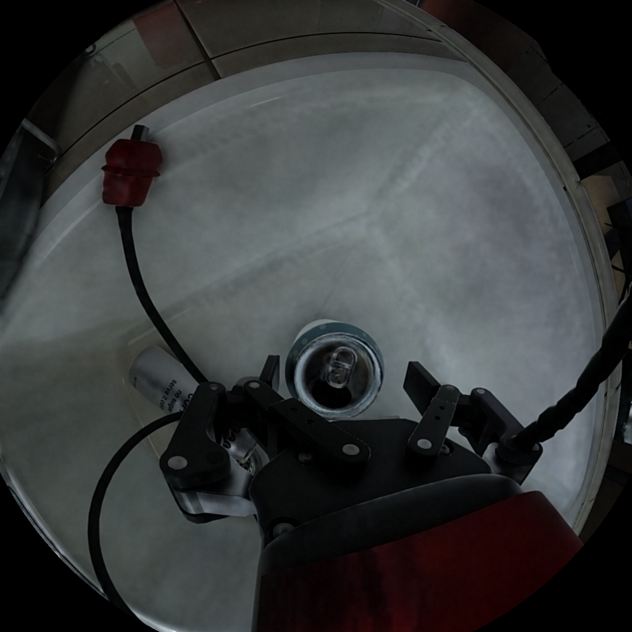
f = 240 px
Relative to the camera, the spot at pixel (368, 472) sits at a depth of 6.3 cm.
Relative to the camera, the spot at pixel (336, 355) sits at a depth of 14.3 cm.
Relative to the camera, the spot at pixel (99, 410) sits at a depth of 19.4 cm.
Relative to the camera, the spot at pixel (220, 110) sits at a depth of 6.3 cm.
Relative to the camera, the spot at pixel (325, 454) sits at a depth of 6.4 cm.
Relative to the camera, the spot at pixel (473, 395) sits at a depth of 10.5 cm.
